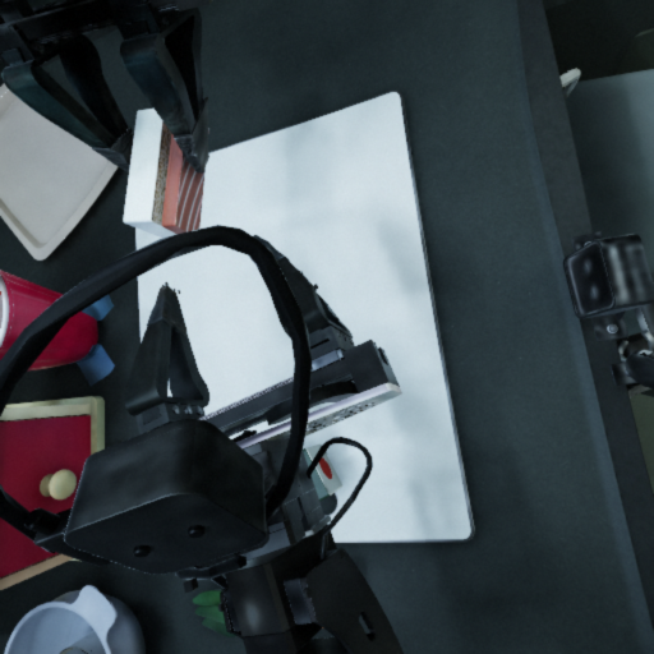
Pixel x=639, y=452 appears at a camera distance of 29 centimetres.
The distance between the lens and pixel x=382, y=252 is 35 centimetres.
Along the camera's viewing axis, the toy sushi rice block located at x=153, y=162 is 26 centimetres out.
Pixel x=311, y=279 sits 37 centimetres from the camera.
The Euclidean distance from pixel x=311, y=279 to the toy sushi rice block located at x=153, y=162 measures 16 centimetres.
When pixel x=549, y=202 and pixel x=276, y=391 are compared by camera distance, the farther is pixel x=549, y=202.
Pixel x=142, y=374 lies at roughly 23 centimetres from the camera.
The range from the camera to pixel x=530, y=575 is 30 centimetres.
